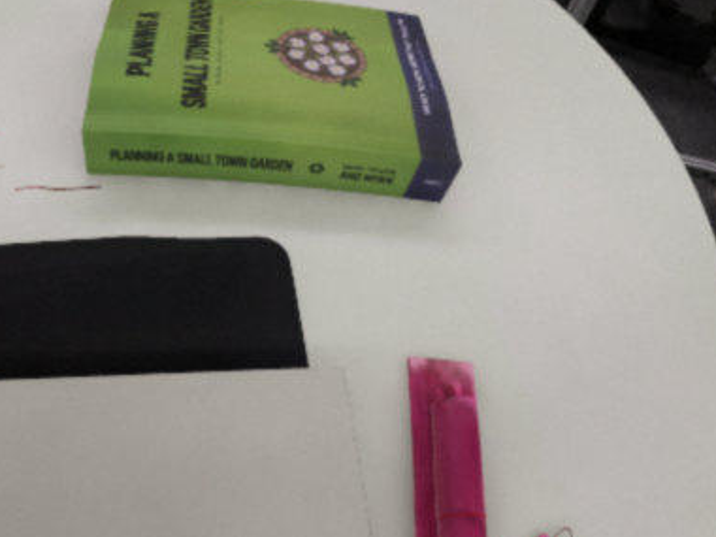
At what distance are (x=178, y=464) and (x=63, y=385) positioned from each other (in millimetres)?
69

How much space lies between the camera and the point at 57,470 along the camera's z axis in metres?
0.262

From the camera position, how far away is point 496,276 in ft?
1.506

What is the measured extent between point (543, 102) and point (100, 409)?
0.491m

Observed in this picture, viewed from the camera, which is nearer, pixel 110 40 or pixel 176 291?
pixel 176 291

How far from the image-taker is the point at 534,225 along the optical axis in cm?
50.0

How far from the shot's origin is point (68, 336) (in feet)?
1.139

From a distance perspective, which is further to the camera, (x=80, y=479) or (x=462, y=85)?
(x=462, y=85)

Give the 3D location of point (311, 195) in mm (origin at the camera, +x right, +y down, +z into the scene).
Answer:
(-31, -51, 455)

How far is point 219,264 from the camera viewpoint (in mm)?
401

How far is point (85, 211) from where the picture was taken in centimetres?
40.1

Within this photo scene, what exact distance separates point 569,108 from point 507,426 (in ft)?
1.153

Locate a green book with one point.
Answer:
(179, 57)

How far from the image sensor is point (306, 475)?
0.294m

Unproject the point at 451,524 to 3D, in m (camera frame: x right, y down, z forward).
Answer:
(0.052, 0.131, 0.322)

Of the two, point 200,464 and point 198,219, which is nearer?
point 200,464

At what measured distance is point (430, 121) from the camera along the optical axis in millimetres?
462

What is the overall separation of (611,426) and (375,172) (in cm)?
23.5
